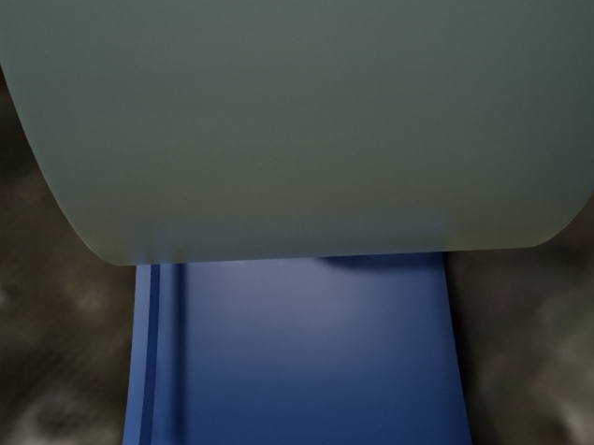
Q1. Depth estimate for the spot at pixel (78, 23), please. Roughly is fine.
A1. 5 centimeters or so.

Q2. Estimate how far from the lens the spot at pixel (253, 394) is. Roughly is fine.
A2. 13 centimeters, roughly.

Q3. The spot at pixel (392, 337) — depth? Roughly is fine.
A3. That's 13 centimeters.

Q4. The spot at pixel (392, 337) from the spot at pixel (309, 243), distance? Roughly is fine.
A4. They're about 6 centimeters apart.

Q5. Between the spot at pixel (309, 243) and the spot at pixel (207, 369), which is nearer the lens?
A5. The closer one is the spot at pixel (309, 243).

Q6. Please compute the straight-line distance between the spot at pixel (78, 23) and the spot at pixel (409, 185). Roughly is fine.
A6. That's roughly 3 centimeters.

Q7. Q: distance between the spot at pixel (253, 394) and the spot at pixel (229, 226)? Roughly is fine.
A7. About 6 centimeters apart.

Q8. The spot at pixel (409, 185) closer than 3 centimeters to the lens?
A8. No.

